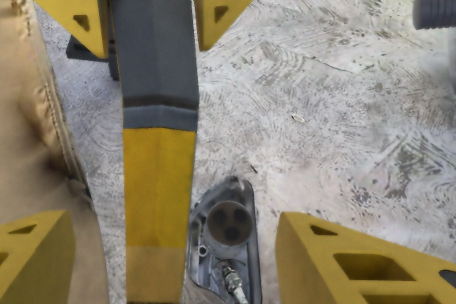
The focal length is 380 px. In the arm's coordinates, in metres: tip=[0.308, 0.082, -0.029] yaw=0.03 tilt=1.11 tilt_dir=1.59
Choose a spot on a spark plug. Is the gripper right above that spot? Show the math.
Spark plug: pixel (232, 286)
Where the gripper would land: (174, 238)
Error right in the image ≈ 0.072 m
Error up in the image ≈ 0.047 m (measured in the arm's xy plane; from this camera angle, the point appears below the landing spot)
Image right, in the arm's axes = (cos(yaw), sin(yaw)) = (cos(0.03), sin(0.03)) = (1.000, 0.030)
Image up, in the arm's axes = (-sin(yaw), cos(yaw)) = (-0.030, 1.000)
Move = error right × image right + error up × image up = 0.072 × (1.000, 0.030) + 0.047 × (-0.030, 1.000) = (0.071, 0.049) m
Goal = tip + move = (0.308, 0.082) + (0.071, 0.049) = (0.379, 0.131) m
Distance to move = √(0.071² + 0.049²) = 0.086 m
Lined up (within 0.02 m)? 0.086 ≥ 0.02, so no
